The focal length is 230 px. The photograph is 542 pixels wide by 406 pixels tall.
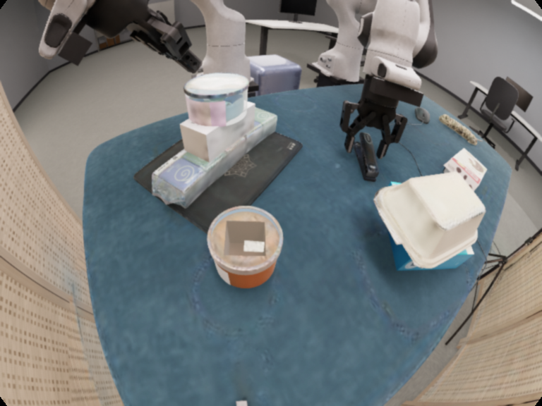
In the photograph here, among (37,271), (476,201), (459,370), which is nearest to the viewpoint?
(476,201)

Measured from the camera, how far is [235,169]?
1.341 feet

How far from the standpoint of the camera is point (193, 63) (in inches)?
10.24

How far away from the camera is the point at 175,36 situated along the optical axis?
17.5cm

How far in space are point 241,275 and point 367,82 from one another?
0.383m

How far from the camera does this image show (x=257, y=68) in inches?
29.34

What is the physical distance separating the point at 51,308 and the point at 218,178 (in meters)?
0.686

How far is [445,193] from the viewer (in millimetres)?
249

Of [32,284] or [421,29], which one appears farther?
[32,284]

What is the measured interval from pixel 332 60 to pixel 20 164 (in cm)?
122.1

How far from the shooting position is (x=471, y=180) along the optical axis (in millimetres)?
413

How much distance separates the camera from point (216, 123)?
0.324m

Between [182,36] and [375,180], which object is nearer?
[182,36]

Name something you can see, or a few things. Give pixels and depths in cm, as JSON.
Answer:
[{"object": "white box", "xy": [202, 137], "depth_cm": 32.1}, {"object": "beige lidded food container", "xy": [447, 203], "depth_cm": 23.7}, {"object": "black stapler", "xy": [370, 168], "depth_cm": 40.7}]

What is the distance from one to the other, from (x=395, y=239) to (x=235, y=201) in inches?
9.50

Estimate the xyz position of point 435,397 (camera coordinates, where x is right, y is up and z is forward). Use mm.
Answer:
(675, -797, 519)

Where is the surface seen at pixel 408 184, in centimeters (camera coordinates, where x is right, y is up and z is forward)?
(17.4, 2.4, 25.3)

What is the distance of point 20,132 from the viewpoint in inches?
17.38
